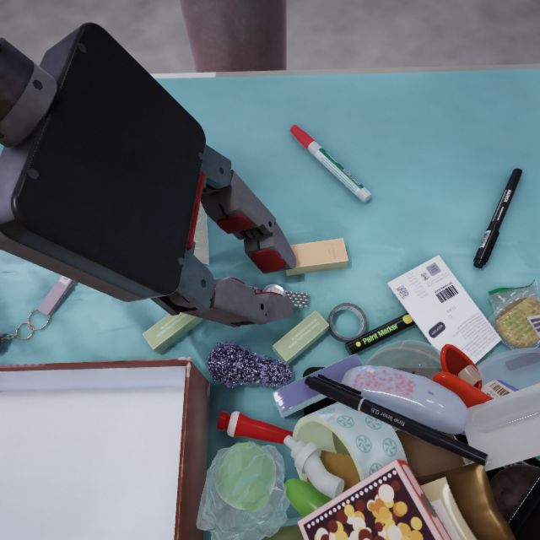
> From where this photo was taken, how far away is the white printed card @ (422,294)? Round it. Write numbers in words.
Forty-three centimetres
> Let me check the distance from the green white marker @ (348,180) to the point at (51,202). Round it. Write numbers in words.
Thirty-six centimetres
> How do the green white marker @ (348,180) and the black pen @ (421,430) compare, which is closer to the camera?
The black pen
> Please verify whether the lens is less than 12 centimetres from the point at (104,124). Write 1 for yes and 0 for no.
0
